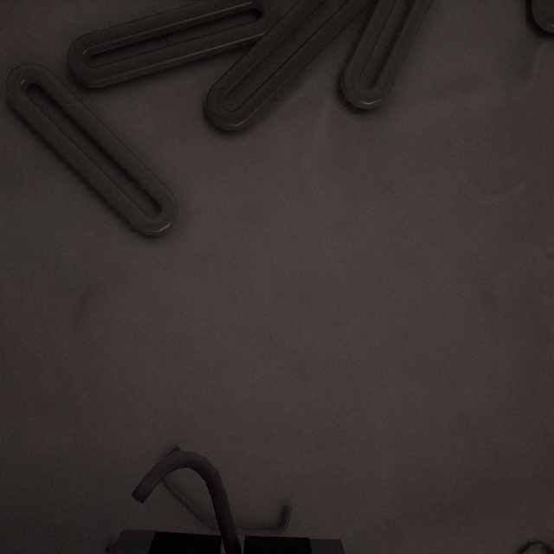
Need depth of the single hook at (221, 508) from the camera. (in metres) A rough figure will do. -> 0.08
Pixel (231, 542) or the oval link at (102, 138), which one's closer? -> pixel (231, 542)
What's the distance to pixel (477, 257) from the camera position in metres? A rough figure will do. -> 0.16
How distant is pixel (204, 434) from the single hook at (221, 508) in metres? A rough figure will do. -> 0.08
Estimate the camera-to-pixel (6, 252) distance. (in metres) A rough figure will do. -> 0.15
